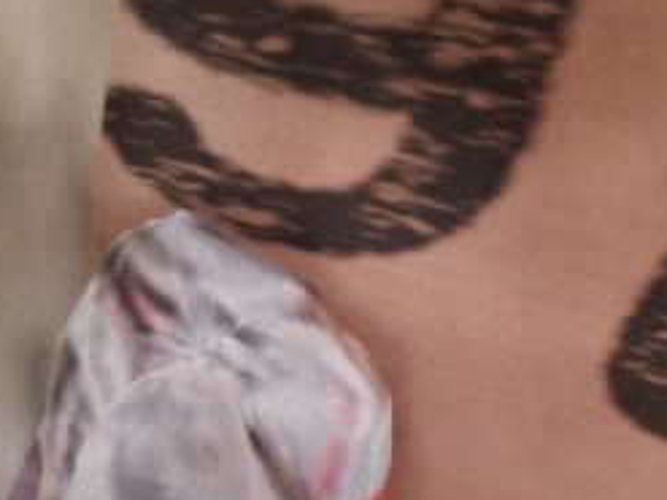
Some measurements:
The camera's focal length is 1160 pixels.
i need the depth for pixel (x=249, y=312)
23.8 cm
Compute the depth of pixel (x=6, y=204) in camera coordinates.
21.4 cm
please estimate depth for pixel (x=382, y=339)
26.6 cm
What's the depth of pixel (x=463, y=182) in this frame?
21.9 cm
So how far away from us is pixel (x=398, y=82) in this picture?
20.3 cm
